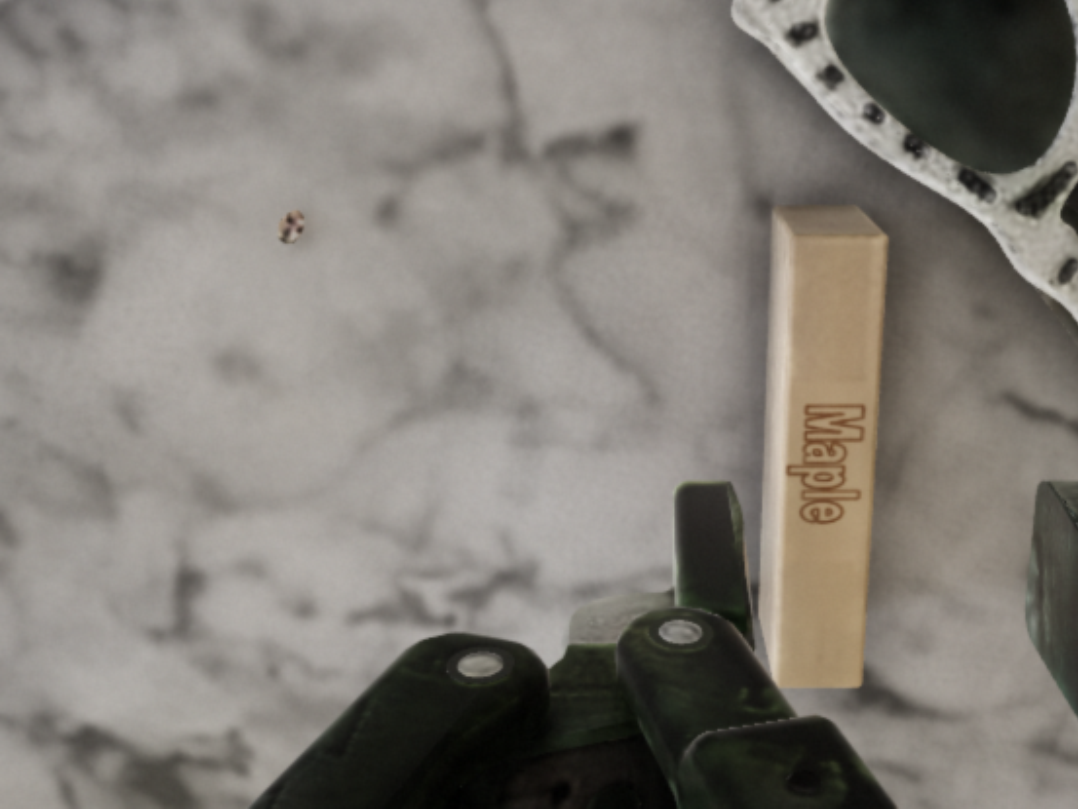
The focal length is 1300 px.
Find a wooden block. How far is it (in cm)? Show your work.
Location: (845, 287)
Edges: (814, 687), (830, 204)
Size in pixels = √((830 - 814)² + (687 - 204)²) = 483 px
Real size ≈ 7.8 cm
Distance from the camera = focal length × real size / size in pixels = 1300 × 7.8 / 483 = 21.0 cm
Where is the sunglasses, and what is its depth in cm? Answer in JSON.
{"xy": [967, 117], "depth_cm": 19.0}
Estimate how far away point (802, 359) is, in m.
0.195
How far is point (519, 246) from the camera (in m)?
0.216
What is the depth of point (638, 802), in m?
0.118
